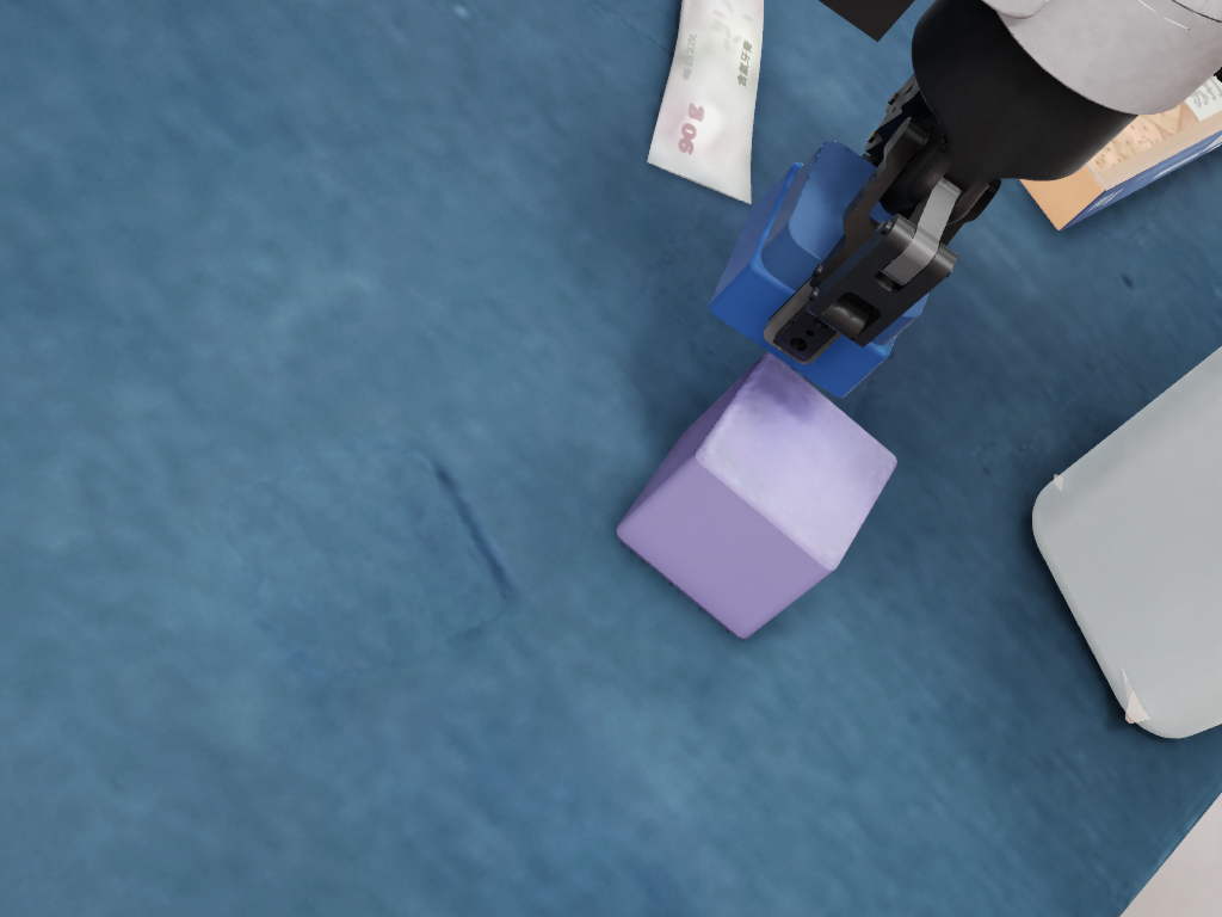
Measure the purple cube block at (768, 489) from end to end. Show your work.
Actual size ≈ 9.8 cm
Endpoints: (682, 593), (837, 407)
Size in pixels = sqrt((837 - 682)^2 + (593 - 407)^2) = 242 px
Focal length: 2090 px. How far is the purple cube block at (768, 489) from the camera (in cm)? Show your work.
Distance = focal length * actual size / size in pixels = 2090 * 9.8 / 242 = 84.6 cm
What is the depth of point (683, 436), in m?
0.880
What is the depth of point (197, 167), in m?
0.840
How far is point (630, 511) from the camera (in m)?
0.847
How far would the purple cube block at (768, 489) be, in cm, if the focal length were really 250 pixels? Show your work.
Distance = focal length * actual size / size in pixels = 250 * 9.8 / 242 = 10.1 cm
